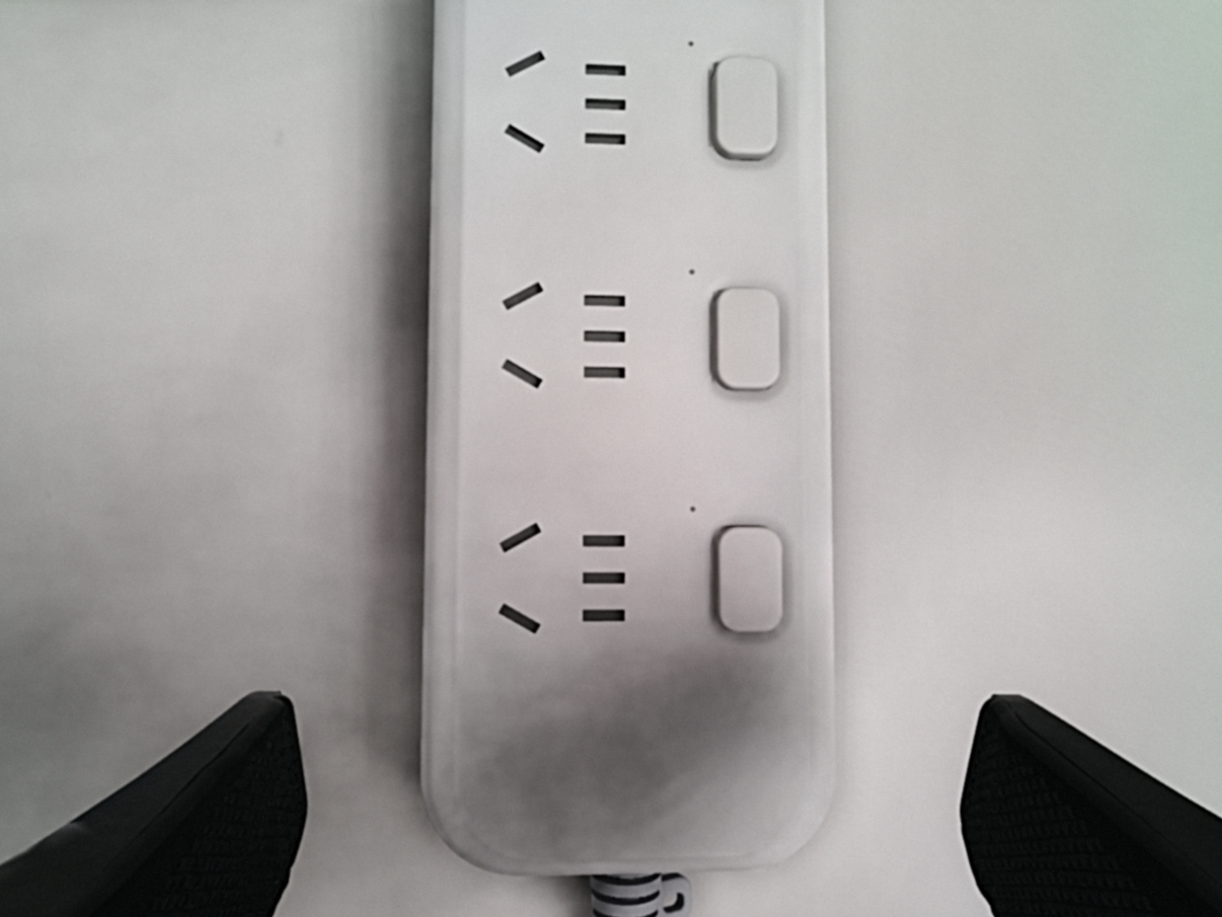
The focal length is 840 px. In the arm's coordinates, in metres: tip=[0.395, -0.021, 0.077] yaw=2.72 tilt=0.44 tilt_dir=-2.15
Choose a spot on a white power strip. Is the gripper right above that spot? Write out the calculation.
White power strip: pixel (700, 657)
Going straight down, the gripper lands at: (618, 706)
Offset right in the image: about 0.014 m
Offset up in the image: about 0.008 m
Image right, in the arm's axes = (cos(yaw), sin(yaw)) = (cos(2.72), sin(2.72)) = (-0.912, 0.409)
Image up, in the arm's axes = (-sin(yaw), cos(yaw)) = (-0.409, -0.912)
Move = offset right * image right + offset up * image up = 0.014 * (-0.912, 0.409) + 0.008 * (-0.409, -0.912) = (-0.016, -0.002) m
New position = tip + move = (0.395, -0.021) + (-0.016, -0.002) = (0.379, -0.023) m
Length of the move = sqrt((-0.016)^2 + (-0.002)^2) = 0.016 m
Lined up (within 0.02 m)? 0.016 < 0.02, so yes
